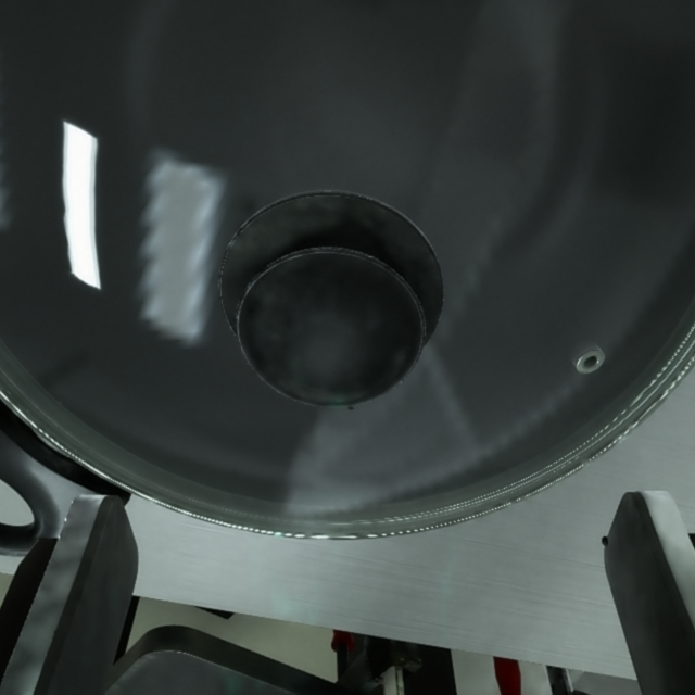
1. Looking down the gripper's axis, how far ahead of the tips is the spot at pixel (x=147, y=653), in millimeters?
143
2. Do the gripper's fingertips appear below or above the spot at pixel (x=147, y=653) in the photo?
above
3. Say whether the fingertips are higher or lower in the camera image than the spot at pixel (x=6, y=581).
higher
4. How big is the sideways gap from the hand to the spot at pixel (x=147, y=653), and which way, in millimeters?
137 to the left
